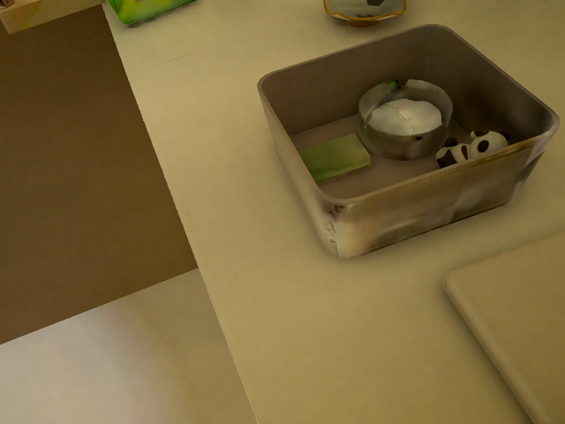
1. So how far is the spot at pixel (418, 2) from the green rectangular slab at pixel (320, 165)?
About 31.6 centimetres
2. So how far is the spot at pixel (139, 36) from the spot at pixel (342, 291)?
About 47.3 centimetres
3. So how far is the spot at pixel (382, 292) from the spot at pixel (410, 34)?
About 24.5 centimetres
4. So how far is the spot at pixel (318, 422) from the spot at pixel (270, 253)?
About 13.6 centimetres
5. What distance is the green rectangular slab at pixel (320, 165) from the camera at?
About 44.9 centimetres
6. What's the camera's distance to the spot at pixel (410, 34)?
About 46.0 centimetres
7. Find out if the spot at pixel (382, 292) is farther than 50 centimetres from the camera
No
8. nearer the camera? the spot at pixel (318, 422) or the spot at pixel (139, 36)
The spot at pixel (318, 422)
